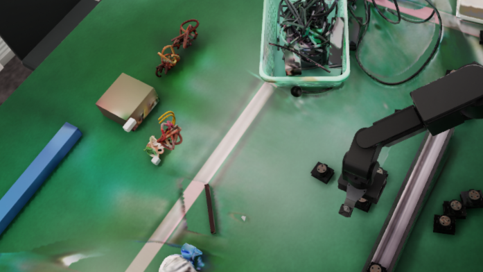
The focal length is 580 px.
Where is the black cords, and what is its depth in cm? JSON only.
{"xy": [303, 41], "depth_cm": 178.9}
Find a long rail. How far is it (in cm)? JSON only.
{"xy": [423, 168], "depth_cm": 156.2}
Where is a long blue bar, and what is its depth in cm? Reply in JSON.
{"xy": [62, 138], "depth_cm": 184.4}
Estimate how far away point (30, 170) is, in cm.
179.7
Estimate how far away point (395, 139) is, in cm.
130.4
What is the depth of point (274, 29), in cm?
195.6
